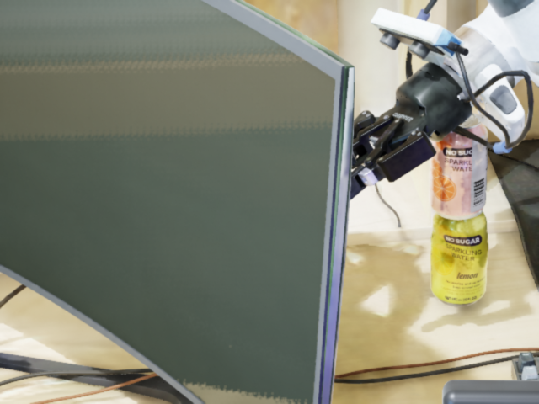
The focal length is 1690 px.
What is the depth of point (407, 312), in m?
2.015
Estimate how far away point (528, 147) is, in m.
2.352
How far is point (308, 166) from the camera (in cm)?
139.7
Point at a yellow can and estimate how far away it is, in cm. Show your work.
Pixel: (470, 243)
Edges: (430, 257), (487, 256)
Size in pixels = √((487 − 430)² + (257 − 256)²) = 57 px
True size ≈ 6.9 cm
Distance from the camera = focal length × true size / size in pixels = 1690 × 6.9 / 57 = 204.6 cm
